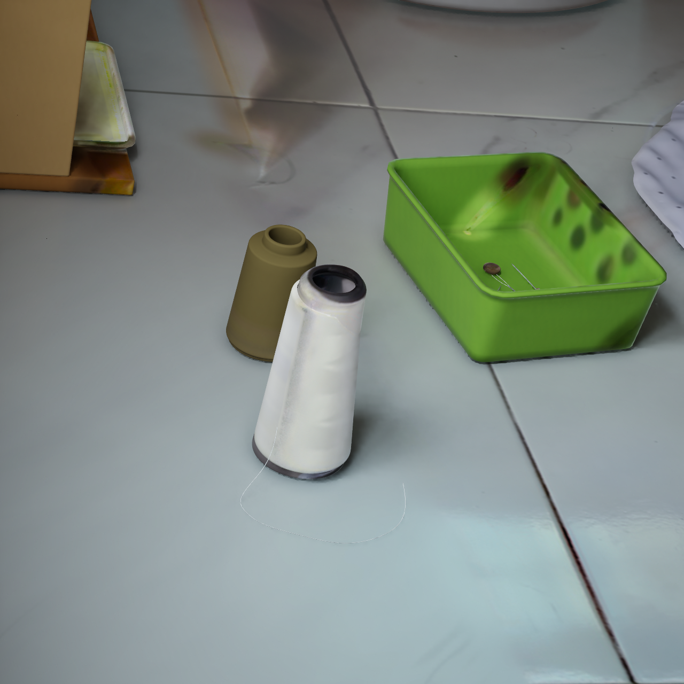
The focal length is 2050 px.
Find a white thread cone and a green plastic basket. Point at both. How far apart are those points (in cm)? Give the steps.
White thread cone: pixel (295, 432), depth ~ 103.4 cm
Green plastic basket: pixel (606, 306), depth ~ 117.6 cm
Gap across the image ~ 18.7 cm
Depth gap = 117.6 - 103.4 = 14.2 cm
Straight-line distance = sqrt(gap across the image**2 + depth gap**2) = sqrt(18.7**2 + 14.2**2) = 23.5 cm
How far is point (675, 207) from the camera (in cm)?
133.9
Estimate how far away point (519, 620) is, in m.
0.99
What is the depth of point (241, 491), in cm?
103.4
